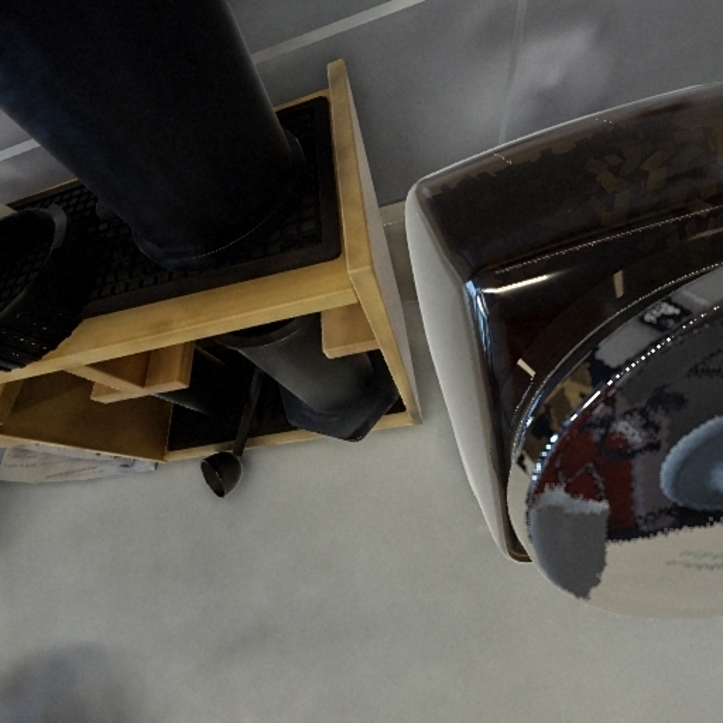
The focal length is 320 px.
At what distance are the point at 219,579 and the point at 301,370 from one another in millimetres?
206

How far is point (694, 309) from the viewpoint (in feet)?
0.214

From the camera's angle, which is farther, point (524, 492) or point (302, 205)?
point (302, 205)

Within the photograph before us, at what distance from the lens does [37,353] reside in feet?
0.395

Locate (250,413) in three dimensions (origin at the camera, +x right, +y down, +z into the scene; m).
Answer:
(-0.095, 0.044, 0.274)

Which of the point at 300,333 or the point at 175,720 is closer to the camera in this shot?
the point at 300,333

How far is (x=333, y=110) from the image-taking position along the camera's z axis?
0.410 ft

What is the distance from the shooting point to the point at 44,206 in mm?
166

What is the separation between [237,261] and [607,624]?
0.285 meters

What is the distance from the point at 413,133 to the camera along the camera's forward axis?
189 mm

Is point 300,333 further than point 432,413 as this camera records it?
No

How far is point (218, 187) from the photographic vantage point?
0.097m

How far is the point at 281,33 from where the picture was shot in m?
0.145

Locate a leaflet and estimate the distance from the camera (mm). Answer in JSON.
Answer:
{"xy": [12, 463], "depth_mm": 353}

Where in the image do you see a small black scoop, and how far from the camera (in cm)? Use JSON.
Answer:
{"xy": [225, 477], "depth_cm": 25.7}

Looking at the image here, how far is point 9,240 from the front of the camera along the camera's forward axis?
145 mm

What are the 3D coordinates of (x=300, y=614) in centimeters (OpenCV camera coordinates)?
(-4.5, 18.6, 23.3)

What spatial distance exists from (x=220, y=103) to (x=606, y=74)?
0.677 ft

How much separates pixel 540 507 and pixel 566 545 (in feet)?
0.064
